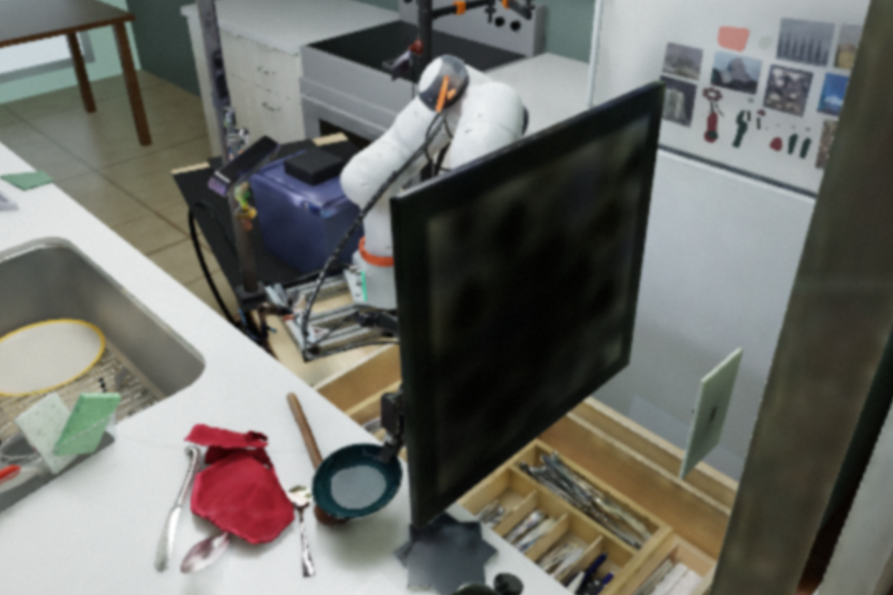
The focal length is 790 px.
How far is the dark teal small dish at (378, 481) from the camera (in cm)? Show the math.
Real size: about 13.0 cm
Edges: (311, 480), (402, 480)
Size in the image = 402 - 311 = 91 px
Depth = focal length * real size / size in the image = 790 * 13.0 / 91 = 112.9 cm
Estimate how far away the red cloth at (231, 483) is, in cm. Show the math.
Real size: about 12.8 cm
Edges: (192, 487), (278, 479)
Size in the image = sqrt((278 - 192)^2 + (487 - 479)^2) = 86 px
Depth = focal length * real size / size in the image = 790 * 12.8 / 86 = 117.6 cm
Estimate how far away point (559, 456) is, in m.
1.400
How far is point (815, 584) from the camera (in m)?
2.083
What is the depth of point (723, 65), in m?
1.637
